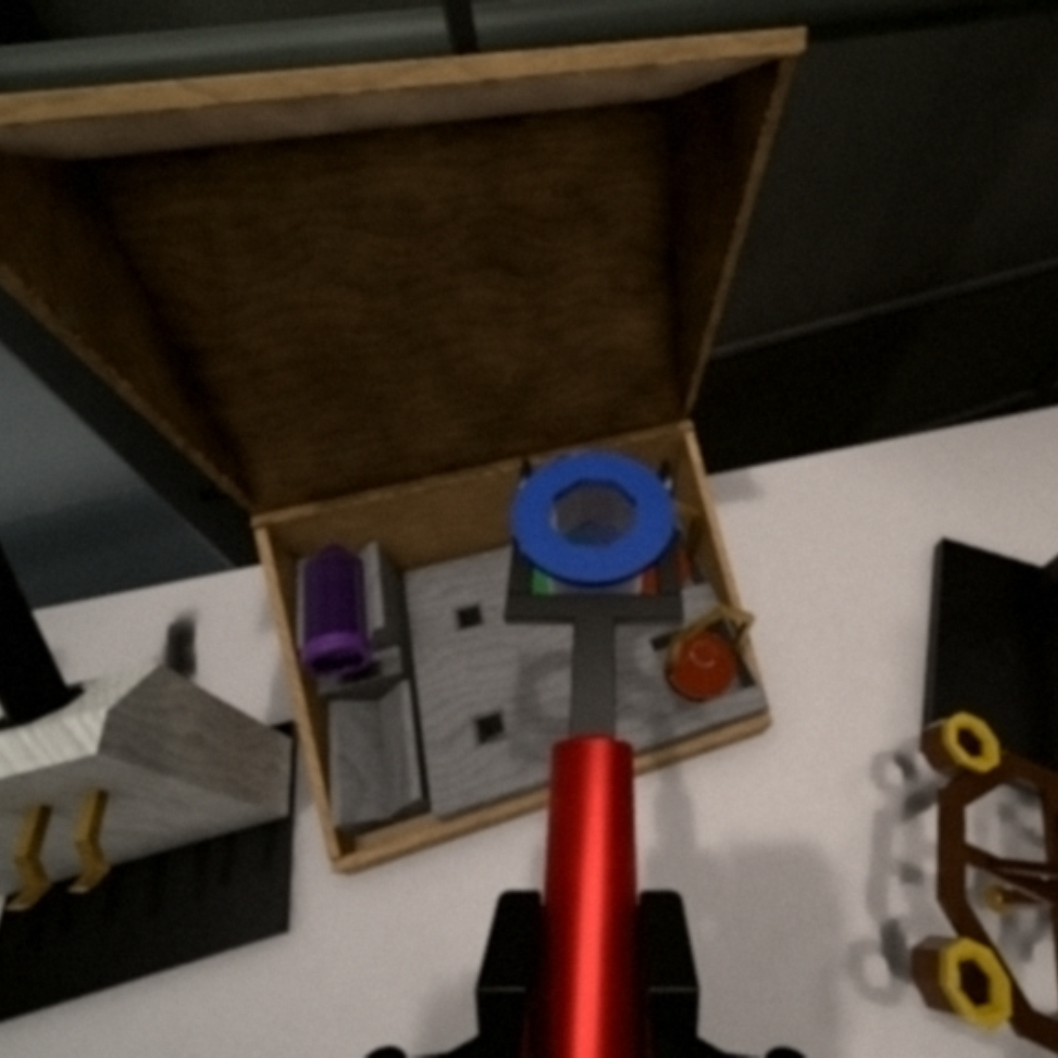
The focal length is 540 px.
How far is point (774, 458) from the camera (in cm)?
114.9
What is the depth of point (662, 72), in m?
0.158
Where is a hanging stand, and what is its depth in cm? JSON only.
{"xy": [1035, 627], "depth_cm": 33.5}
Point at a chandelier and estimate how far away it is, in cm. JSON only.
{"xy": [950, 976], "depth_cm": 18.7}
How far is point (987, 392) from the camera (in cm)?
129.8
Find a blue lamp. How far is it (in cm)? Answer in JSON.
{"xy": [614, 515], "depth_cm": 16.6}
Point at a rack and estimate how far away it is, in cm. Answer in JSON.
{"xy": [65, 801], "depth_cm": 19.3}
